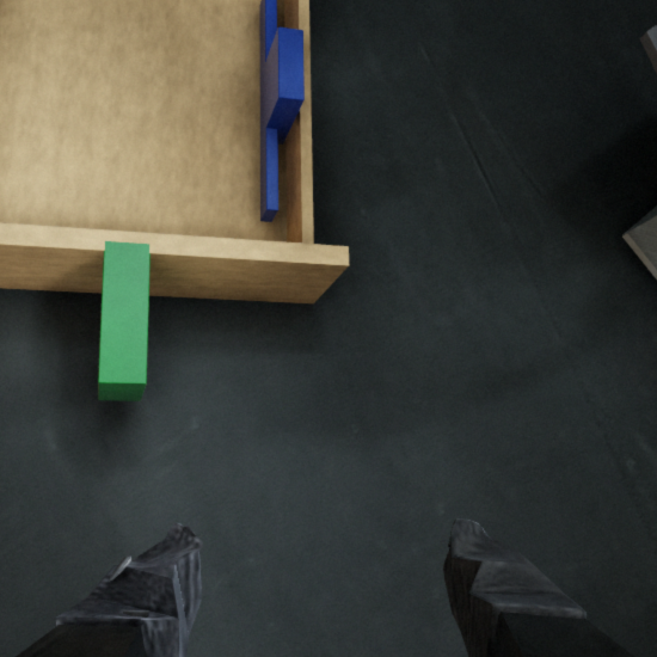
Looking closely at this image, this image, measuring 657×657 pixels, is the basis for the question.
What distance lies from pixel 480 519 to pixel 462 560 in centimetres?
14.7

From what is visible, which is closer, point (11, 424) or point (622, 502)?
point (11, 424)

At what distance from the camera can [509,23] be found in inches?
12.63

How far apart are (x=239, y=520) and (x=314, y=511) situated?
0.077ft

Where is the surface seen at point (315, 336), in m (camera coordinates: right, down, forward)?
(-0.004, 0.003, 0.270)

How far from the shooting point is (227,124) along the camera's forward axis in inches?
10.87

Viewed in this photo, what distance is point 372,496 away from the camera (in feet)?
0.86

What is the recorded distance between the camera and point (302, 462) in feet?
0.85

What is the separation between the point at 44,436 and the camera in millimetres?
241

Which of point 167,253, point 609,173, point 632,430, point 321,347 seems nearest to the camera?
point 167,253

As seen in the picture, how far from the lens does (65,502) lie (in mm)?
239

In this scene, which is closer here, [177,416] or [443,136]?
[177,416]

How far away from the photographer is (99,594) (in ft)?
0.39

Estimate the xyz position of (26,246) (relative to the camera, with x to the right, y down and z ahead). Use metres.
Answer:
(-0.077, -0.021, 0.212)

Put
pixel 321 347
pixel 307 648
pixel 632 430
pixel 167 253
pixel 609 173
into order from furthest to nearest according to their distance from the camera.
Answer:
pixel 609 173, pixel 632 430, pixel 321 347, pixel 307 648, pixel 167 253

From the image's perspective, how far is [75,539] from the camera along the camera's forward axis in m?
0.24

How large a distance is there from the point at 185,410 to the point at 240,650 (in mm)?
72

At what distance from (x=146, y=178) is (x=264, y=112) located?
0.04 meters

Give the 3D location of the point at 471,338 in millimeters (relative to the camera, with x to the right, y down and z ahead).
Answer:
(49, 3, 285)

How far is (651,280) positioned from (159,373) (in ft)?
0.60

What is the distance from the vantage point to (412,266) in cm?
28.5

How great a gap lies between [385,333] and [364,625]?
0.09 meters

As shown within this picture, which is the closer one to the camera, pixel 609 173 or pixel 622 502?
pixel 622 502
